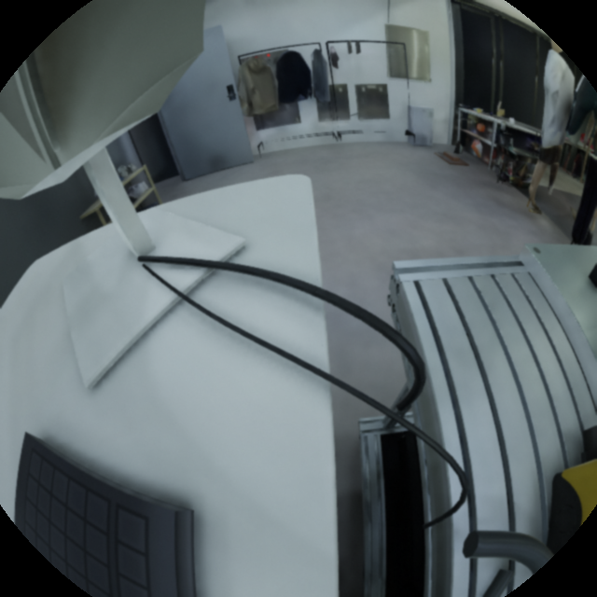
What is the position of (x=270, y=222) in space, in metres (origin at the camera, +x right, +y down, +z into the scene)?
(-0.026, -0.069, 0.220)

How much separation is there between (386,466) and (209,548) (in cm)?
70.3

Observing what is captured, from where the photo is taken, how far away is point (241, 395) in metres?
0.116

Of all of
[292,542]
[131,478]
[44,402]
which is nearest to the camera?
[292,542]

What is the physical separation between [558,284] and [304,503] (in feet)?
0.943

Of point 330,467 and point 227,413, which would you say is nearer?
point 330,467

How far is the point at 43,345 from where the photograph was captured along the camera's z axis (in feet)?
0.537

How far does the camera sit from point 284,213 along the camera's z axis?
8.96 inches

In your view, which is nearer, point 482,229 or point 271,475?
point 271,475

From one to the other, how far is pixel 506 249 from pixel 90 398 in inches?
78.48

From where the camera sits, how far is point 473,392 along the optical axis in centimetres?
13.8

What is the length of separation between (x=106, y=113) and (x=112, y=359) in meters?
0.165

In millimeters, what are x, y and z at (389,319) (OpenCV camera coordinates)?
(418, 97, 1096)

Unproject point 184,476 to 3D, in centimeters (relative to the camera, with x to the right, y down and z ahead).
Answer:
(-5.4, 8.4, 8.9)

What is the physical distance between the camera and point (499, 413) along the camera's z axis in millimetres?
122

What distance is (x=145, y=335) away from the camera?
0.152 metres

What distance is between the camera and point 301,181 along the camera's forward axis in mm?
276

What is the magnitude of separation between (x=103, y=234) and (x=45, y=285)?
135mm

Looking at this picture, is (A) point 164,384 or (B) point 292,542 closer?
(B) point 292,542

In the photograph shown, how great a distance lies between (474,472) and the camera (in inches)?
4.02

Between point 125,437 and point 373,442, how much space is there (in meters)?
0.715

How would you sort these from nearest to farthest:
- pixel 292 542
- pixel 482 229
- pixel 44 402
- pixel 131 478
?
pixel 292 542
pixel 131 478
pixel 44 402
pixel 482 229

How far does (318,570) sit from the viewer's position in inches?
2.21
